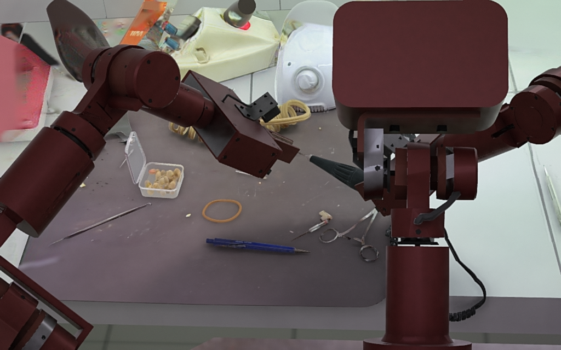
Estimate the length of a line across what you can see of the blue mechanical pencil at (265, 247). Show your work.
Real span ≈ 13.9 cm
Edges: (205, 241), (310, 252)
Span in the image = √((310 - 205)² + (252 - 241)²) = 106 px
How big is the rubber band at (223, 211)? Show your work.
Real span ≈ 5.2 cm
Edges: (202, 211), (240, 211)
Span in the image = 240 - 202 = 38 px
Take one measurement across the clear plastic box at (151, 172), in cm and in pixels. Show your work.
Real span ≈ 9.4 cm
Edges: (124, 153), (178, 192)
Span in the image = √((178 - 124)² + (192 - 153)²) = 67 px
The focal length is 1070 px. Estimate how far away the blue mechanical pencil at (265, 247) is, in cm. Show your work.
Depth = focal length × real span / span in the image = 1070 × 13.9 / 106 = 140.3 cm
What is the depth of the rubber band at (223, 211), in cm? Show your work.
Depth = focal length × real span / span in the image = 1070 × 5.2 / 38 = 146.4 cm
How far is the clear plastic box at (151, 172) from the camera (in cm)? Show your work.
Depth = focal length × real span / span in the image = 1070 × 9.4 / 67 = 150.1 cm
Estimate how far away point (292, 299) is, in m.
1.328
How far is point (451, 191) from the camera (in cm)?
66.7
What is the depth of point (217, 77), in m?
1.662
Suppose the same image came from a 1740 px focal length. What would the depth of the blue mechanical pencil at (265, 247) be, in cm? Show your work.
Depth = focal length × real span / span in the image = 1740 × 13.9 / 106 = 228.2 cm
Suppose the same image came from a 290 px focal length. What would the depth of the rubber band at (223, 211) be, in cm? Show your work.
Depth = focal length × real span / span in the image = 290 × 5.2 / 38 = 39.7 cm
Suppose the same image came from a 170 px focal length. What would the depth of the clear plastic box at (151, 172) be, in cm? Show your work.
Depth = focal length × real span / span in the image = 170 × 9.4 / 67 = 23.9 cm
